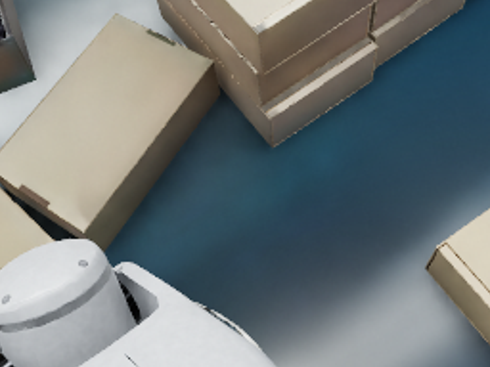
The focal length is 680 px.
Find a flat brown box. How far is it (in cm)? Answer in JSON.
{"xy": [100, 153], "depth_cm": 56.4}
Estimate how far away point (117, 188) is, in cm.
54.7
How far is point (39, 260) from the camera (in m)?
0.378
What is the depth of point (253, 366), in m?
0.306
